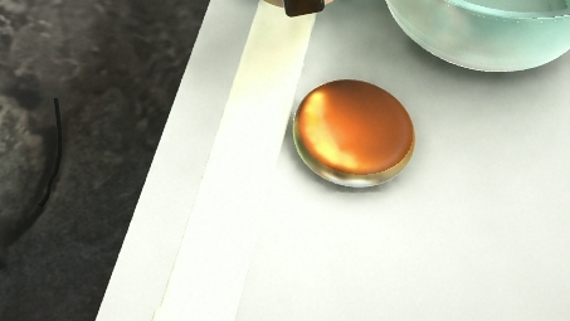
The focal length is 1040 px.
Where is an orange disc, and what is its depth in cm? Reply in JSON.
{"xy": [378, 149], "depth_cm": 54.2}
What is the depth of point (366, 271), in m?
0.509
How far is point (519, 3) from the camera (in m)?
0.642
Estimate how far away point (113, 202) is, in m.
1.471
